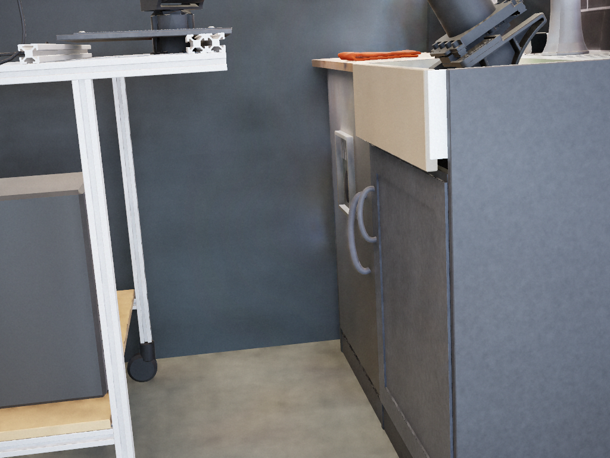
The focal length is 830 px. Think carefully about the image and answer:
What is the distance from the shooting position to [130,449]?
978 mm

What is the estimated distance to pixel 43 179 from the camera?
1064 millimetres

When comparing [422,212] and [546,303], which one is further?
[422,212]

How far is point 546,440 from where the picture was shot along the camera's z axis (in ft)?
2.976

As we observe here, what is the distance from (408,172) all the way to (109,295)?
0.371 m

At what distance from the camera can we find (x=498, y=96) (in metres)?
0.818

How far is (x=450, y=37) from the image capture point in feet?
2.910

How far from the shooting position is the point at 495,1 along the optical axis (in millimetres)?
1307

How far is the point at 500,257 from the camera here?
854 mm

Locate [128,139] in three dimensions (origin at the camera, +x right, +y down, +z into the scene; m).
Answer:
(-0.299, -0.152, 1.412)

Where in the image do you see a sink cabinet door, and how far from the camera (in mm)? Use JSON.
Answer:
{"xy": [413, 376], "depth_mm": 1053}

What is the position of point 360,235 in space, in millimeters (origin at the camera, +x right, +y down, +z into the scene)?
(88, 10, 1309)

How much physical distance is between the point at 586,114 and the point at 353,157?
1.682 feet

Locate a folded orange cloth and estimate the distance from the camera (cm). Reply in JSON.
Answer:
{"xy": [387, 55], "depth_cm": 124.1}

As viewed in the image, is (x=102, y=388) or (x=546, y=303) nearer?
(x=546, y=303)

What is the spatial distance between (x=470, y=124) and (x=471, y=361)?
24.8cm

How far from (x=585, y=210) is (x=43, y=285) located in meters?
0.617

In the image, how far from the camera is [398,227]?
1.059 meters

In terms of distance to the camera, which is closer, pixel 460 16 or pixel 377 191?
pixel 460 16
